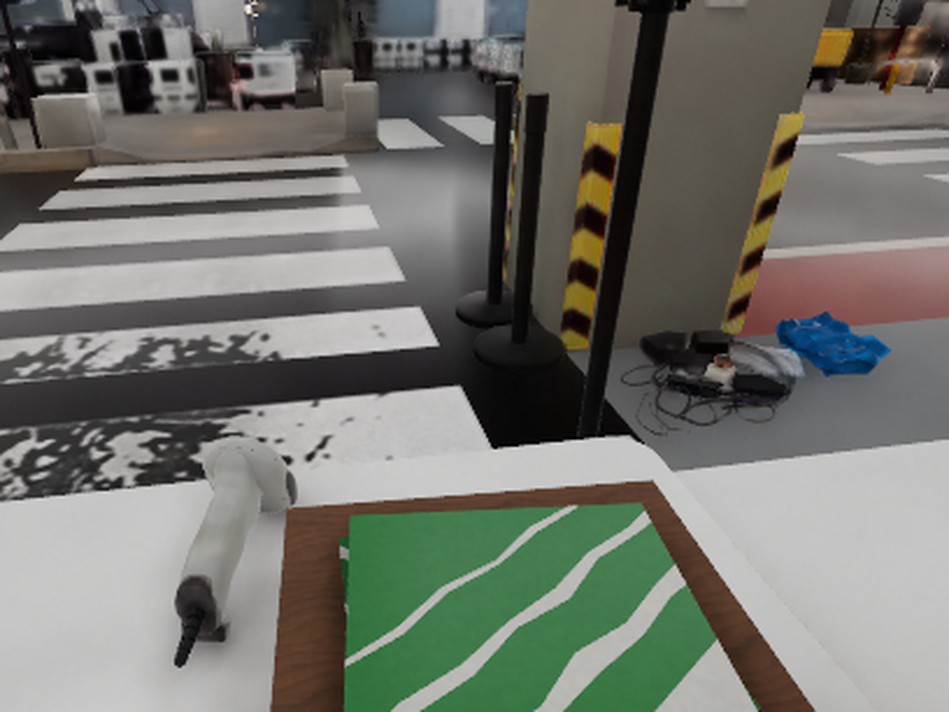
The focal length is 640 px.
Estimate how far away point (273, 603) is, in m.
0.463
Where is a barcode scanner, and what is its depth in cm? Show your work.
Pixel: (212, 566)
Edges: (216, 641), (258, 442)
Span in pixels = √((258 - 216)² + (641 - 442)²) = 203 px
Physical span ≈ 14.4 cm
Distance from the camera = focal length × physical span / span in pixels = 640 × 14.4 / 203 = 45.4 cm
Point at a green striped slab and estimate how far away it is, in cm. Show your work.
Pixel: (505, 668)
Edges: (346, 634), (704, 615)
Span in pixels = √((704 - 346)² + (634 - 615)²) = 359 px
Physical span ≈ 15.0 cm
Distance from the camera = focal length × physical span / span in pixels = 640 × 15.0 / 359 = 26.7 cm
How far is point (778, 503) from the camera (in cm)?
61.0
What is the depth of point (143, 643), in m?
0.436
